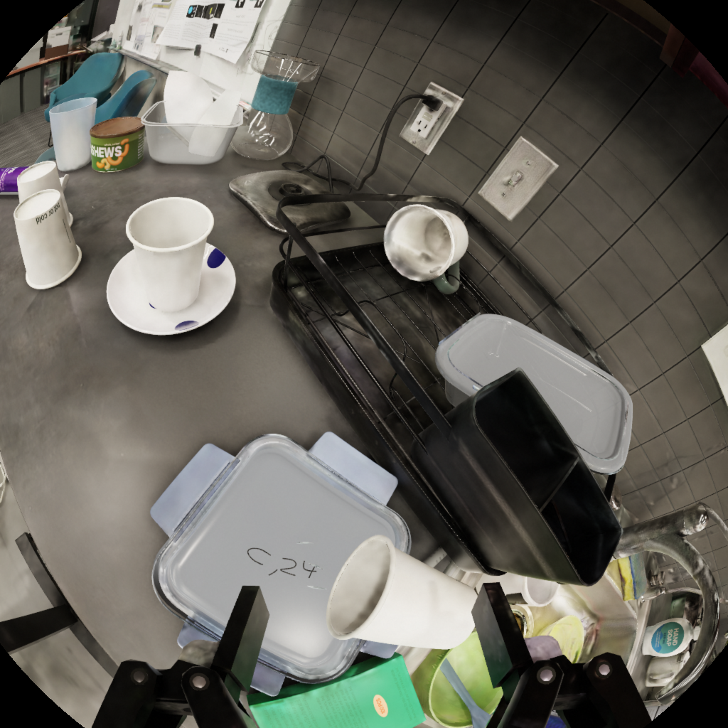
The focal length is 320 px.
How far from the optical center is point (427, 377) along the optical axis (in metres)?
0.357

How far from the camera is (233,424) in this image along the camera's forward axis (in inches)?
9.94

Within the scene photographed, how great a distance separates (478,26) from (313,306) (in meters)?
0.477

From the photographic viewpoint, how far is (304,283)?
25.9 centimetres

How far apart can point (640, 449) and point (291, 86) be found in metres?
0.874

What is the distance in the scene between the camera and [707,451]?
10.94 inches

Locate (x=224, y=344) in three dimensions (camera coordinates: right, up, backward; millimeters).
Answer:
(-136, 19, -287)

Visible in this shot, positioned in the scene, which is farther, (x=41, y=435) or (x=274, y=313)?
(x=274, y=313)

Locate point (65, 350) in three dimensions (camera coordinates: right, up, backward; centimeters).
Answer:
(-28.4, 1.3, -20.5)

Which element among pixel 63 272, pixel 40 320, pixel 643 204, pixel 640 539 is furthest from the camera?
pixel 640 539

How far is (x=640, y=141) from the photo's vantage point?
0.209 meters

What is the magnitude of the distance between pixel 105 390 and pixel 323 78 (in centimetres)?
62.7

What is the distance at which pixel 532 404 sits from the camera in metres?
0.182

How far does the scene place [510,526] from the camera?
0.168m

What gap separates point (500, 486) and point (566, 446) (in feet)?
0.181

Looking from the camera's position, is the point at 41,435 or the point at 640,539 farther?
the point at 640,539

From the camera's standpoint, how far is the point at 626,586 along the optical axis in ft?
1.010
